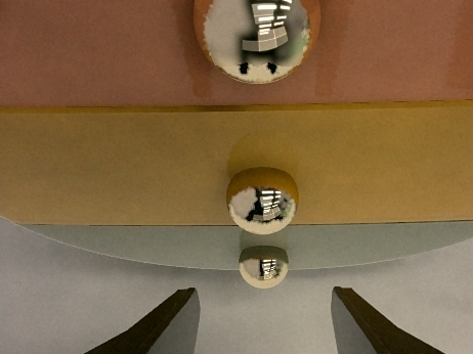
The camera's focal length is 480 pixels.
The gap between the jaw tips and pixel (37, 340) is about 19.3cm.
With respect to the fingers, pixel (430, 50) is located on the right.
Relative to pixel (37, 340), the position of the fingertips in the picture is higher.
